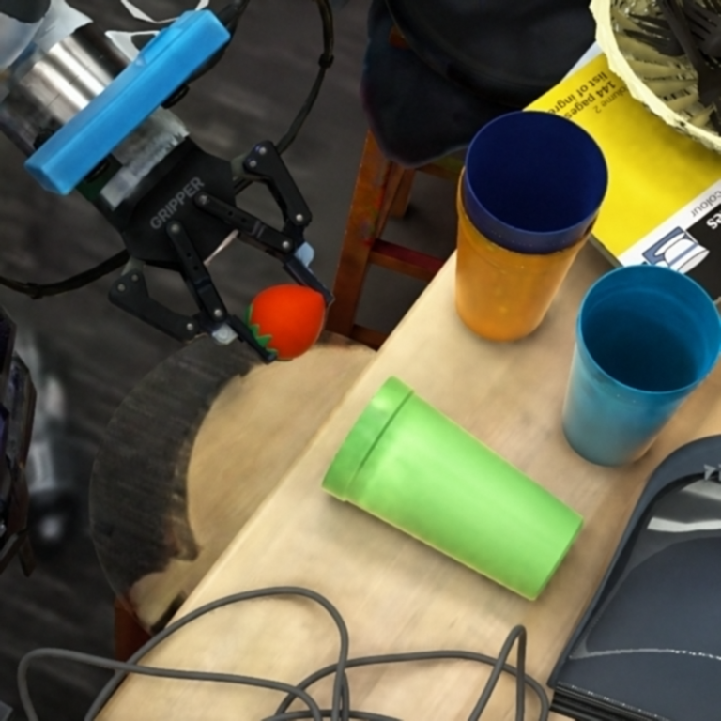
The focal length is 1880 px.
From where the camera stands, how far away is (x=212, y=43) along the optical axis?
1.072 m

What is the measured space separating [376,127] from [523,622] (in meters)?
0.564

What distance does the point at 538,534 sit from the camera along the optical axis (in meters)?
1.160

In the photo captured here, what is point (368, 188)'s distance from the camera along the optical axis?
186.8 centimetres

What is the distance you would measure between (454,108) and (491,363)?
0.409 meters

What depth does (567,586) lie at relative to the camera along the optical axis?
121.6cm

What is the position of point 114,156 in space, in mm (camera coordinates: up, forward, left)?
(121, 1119, 147)

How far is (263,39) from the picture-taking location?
251.5 cm

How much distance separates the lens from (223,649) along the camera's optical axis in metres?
1.186

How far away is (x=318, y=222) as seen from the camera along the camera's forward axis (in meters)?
2.408

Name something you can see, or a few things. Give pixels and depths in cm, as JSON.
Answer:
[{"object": "tangled dark grey cable", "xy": [343, 713], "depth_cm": 111.1}, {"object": "blue cup", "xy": [627, 365], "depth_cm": 125.1}, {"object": "green cup", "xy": [502, 517], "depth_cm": 116.1}, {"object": "dark fork", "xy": [708, 86], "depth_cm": 127.5}, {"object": "toy strawberry", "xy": [289, 323], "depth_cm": 114.0}, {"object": "black utensils", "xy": [673, 40], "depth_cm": 129.2}]

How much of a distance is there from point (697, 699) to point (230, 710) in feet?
0.961

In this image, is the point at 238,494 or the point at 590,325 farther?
the point at 238,494

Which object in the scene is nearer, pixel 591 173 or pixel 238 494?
pixel 591 173

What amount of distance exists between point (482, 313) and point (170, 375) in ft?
1.059

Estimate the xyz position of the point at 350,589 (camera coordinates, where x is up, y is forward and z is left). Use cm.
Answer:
(-14.7, 120.7, 0.6)

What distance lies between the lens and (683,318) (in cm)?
117.2

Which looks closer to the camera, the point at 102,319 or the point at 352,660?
the point at 352,660
